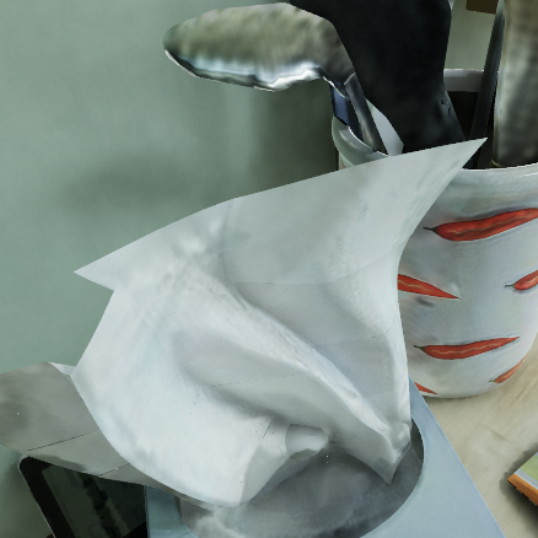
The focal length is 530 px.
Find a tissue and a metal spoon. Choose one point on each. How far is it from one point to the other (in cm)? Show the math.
Tissue: at (151, 339), depth ≈ 12.6 cm
Metal spoon: at (252, 46), depth ≈ 20.8 cm
Offset in the image plane ≈ 10.2 cm
Depth offset = 20.8 − 12.6 = 8.2 cm
Straight-line distance = √(offset in the image plane² + depth offset²) = √(10.2² + 8.2²) = 13.1 cm
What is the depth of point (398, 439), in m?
0.194
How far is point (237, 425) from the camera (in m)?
0.168
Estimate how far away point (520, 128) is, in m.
0.276
